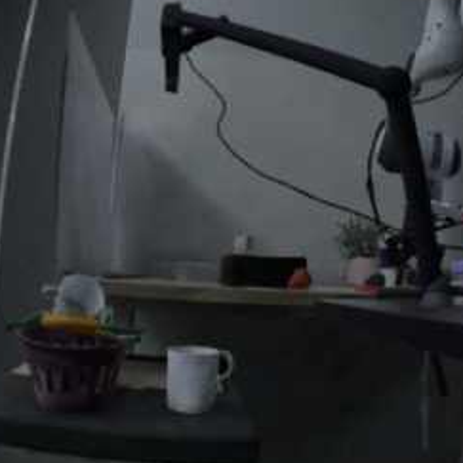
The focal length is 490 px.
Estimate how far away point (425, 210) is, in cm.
43.9
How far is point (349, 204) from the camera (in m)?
1.70
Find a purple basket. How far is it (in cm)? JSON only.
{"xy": [88, 401], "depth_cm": 58.4}
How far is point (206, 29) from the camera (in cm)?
62.0
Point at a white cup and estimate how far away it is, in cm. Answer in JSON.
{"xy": [80, 290], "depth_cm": 76.0}
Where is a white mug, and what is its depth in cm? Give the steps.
Location: (187, 364)
Opposite edges: (167, 380), (220, 380)
Span in the image = 220 − 167 = 53 px
Physical span ≈ 7.3 cm
Distance = focal length × physical span ÷ span in the image = 490 × 7.3 ÷ 53 = 67.5 cm
